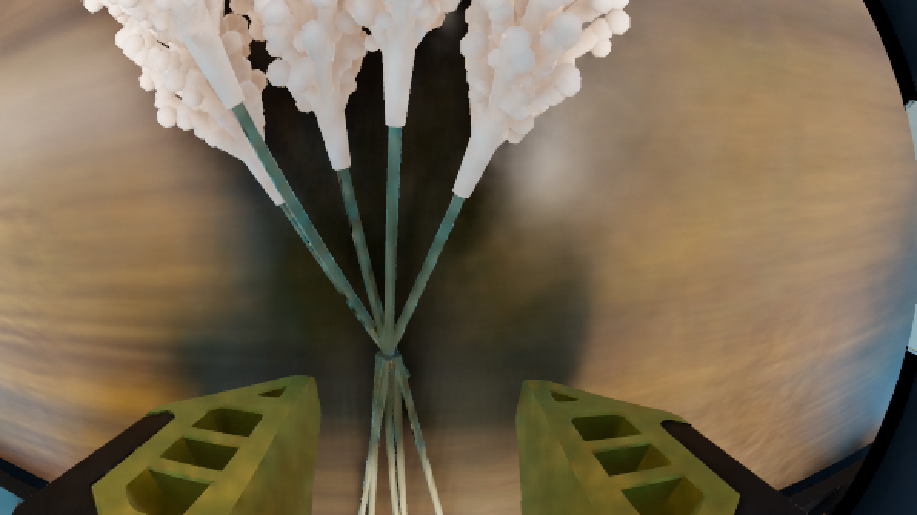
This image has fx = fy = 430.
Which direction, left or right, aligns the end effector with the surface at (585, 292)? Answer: right
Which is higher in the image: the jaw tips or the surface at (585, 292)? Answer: the surface at (585, 292)
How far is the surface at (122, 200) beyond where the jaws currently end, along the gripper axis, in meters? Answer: about 0.008 meters
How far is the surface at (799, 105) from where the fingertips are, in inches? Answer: about 4.7 inches
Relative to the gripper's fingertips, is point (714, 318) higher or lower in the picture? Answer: higher
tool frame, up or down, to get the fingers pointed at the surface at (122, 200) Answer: up
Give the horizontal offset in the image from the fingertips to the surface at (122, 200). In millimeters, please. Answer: left 69 millimeters
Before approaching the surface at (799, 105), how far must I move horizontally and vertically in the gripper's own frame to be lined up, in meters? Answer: right 0.096 meters, up 0.068 meters
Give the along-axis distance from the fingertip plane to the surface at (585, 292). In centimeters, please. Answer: about 1.1 centimeters
